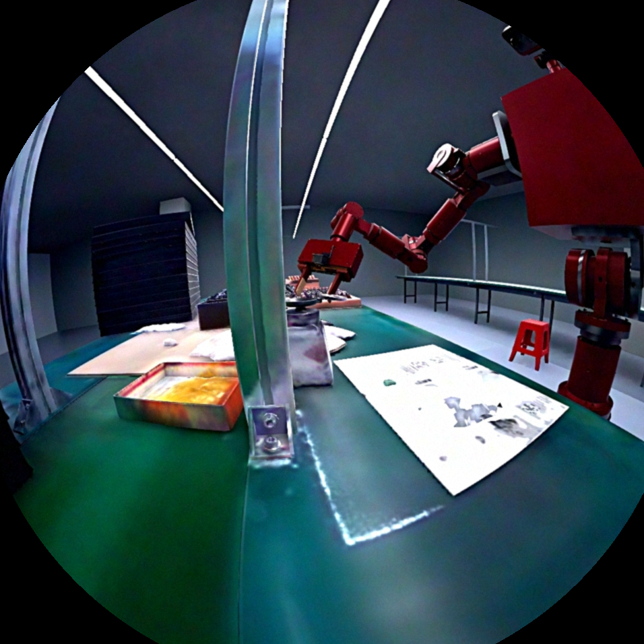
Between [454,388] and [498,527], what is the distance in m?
0.181

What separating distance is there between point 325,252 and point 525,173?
0.481m

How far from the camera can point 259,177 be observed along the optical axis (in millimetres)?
153

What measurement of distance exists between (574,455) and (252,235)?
12.51 inches

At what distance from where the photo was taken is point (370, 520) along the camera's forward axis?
10.6 cm

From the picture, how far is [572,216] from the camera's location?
0.706 ft

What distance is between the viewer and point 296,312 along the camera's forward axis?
285mm

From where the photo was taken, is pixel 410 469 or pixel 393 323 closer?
pixel 410 469

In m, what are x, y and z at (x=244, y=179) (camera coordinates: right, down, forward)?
(-0.057, -0.104, 0.152)

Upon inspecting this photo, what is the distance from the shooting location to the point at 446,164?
48.5cm

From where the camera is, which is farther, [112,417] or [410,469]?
[112,417]

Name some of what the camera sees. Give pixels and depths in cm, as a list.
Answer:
- stained white paper [468,448]: 15.0 cm
- aluminium post [256,359]: 18.2 cm

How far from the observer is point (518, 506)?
0.085m

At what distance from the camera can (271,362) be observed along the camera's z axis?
0.182 metres

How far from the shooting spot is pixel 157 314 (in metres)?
0.724

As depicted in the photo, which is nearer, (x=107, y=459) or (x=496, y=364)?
(x=107, y=459)

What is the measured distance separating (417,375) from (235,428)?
8.91 inches

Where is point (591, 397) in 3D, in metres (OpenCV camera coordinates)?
(0.457, 0.122, 0.218)
